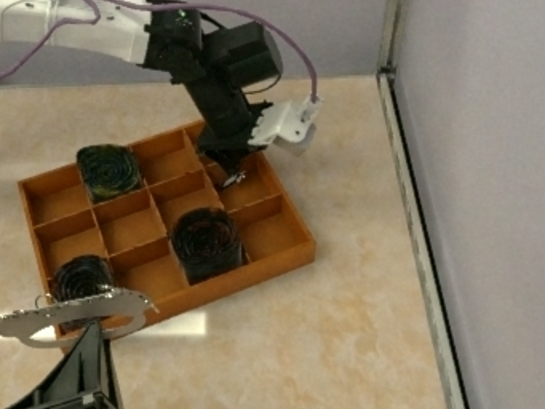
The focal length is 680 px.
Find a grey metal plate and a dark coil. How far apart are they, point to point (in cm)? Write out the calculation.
Grey metal plate: pixel (10, 328), depth ~ 62.2 cm
Dark coil: pixel (218, 237), depth ~ 87.9 cm
Difference in the image plane ~ 20.4 cm
Depth difference = 87.9 - 62.2 = 25.7 cm
Distance = sqrt(difference in the image plane**2 + depth difference**2) = sqrt(20.4**2 + 25.7**2) = 32.8 cm
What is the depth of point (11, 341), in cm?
87.3
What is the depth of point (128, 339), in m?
0.86
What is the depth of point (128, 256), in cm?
90.3
